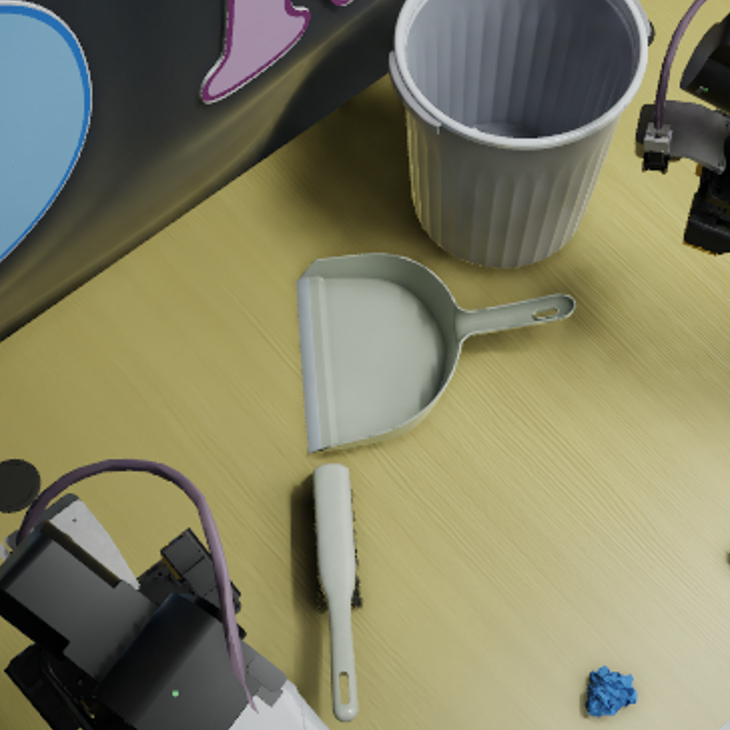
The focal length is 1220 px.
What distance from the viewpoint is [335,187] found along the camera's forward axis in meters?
1.405

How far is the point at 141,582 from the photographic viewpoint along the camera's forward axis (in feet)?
2.574

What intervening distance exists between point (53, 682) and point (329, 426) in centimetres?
64.6

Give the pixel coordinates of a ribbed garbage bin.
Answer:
[552, 55]

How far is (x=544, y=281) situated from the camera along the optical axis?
1.344 m

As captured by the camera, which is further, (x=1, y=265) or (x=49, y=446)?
(x=49, y=446)

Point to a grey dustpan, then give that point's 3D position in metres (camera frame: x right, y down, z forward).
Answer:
[359,388], at (-0.005, 0.025, 1.289)

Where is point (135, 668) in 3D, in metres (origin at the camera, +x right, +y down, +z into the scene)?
(-0.116, 0.153, 0.613)

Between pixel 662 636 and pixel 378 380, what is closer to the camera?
pixel 662 636

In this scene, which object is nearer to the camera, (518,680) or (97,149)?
(97,149)

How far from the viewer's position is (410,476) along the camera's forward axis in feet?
4.092

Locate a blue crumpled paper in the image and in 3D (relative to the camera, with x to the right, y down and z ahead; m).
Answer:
[604, 680], at (0.224, 0.296, 1.123)

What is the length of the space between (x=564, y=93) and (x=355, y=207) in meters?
0.263

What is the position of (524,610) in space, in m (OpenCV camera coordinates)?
(0.156, 0.241, 1.182)

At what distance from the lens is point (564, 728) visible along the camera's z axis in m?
1.131

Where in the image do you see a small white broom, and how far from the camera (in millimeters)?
(341, 538), 1159 millimeters

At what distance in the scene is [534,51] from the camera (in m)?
1.319

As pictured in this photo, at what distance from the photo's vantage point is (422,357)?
1303 mm

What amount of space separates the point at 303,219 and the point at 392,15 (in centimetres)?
41.5

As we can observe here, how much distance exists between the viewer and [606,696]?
111.6 cm

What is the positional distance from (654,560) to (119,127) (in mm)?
655
